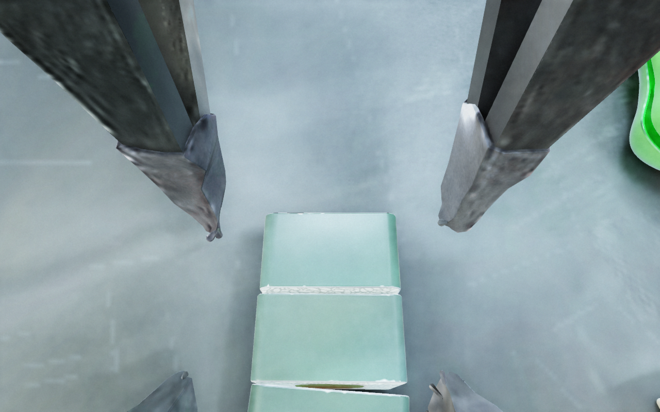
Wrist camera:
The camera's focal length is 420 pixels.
As the crow flies, the point at column 471, row 270 to the sushi slice located at column 337, row 346 is 7 centimeters.
Along the camera's viewing axis, the sushi slice located at column 337, row 346 is 10 centimeters out.
Of the two, the point at column 488, row 110 and the point at column 37, row 391, the farther is the point at column 37, row 391.
Compared with the point at column 47, row 38, the point at column 348, row 17 is farther from the lens by 14 centimeters.
The range from the camera to the point at column 607, row 52 is 7 centimeters.
The point at column 333, row 284 has a depth from the camera of 11 centimeters.
The camera sees the point at column 471, row 270 at a depth of 15 centimeters.
